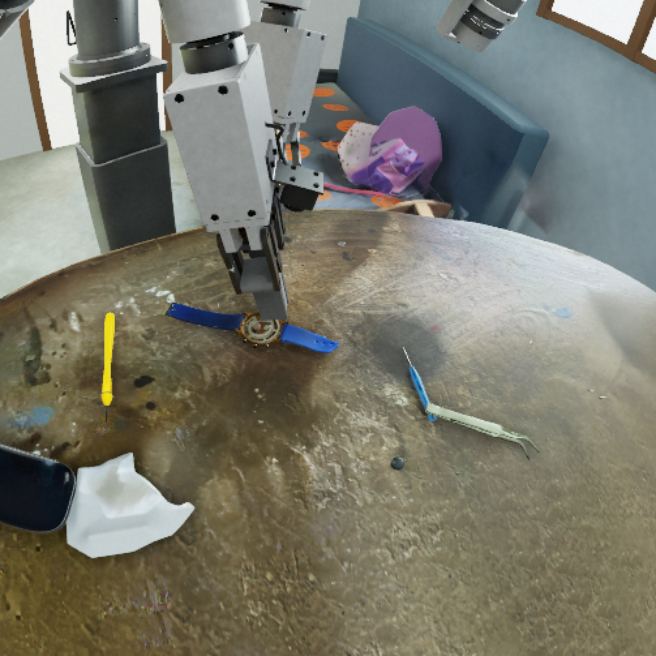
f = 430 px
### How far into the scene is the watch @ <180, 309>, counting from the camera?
40.2cm.

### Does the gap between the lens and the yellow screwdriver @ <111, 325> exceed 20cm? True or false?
True.

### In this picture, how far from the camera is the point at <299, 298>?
43.5cm.

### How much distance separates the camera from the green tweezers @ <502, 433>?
34.6cm.

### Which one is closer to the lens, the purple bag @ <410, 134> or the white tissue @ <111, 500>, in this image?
The white tissue.

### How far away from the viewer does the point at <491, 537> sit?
29.6cm.

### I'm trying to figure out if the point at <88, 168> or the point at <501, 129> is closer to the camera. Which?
The point at <88, 168>.

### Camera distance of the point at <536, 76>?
133.5cm.

